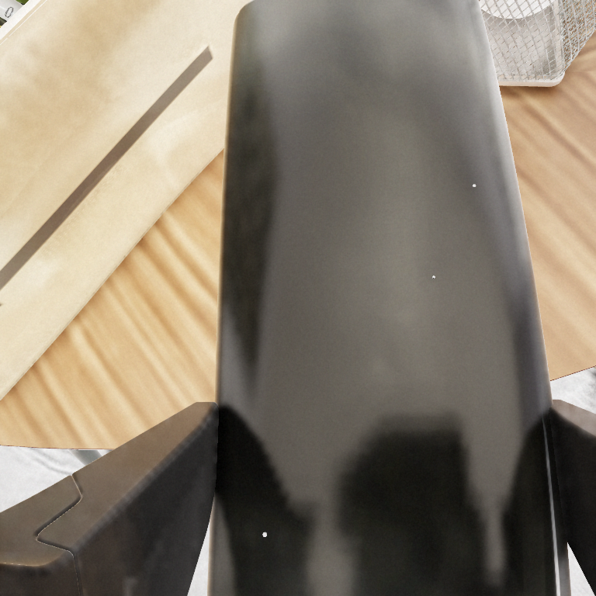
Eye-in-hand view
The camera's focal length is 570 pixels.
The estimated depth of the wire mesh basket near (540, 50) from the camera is 24 cm.
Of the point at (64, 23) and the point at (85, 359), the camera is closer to the point at (64, 23).
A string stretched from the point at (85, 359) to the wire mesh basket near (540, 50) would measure 22 cm.
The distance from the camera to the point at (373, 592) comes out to 9 cm.
